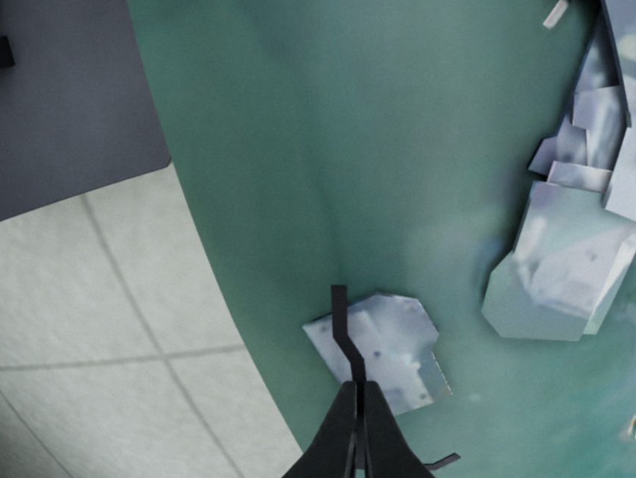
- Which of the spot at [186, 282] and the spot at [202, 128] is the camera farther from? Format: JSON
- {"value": "spot at [186, 282]"}
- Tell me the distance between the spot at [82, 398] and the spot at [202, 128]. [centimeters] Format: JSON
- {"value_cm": 148.7}
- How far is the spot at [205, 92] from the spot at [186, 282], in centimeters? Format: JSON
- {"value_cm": 98.1}
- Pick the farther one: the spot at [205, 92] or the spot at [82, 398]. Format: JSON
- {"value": "spot at [82, 398]"}
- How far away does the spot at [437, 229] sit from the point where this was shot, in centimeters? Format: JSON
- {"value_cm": 11.9}
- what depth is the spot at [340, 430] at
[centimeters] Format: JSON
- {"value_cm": 8.9}
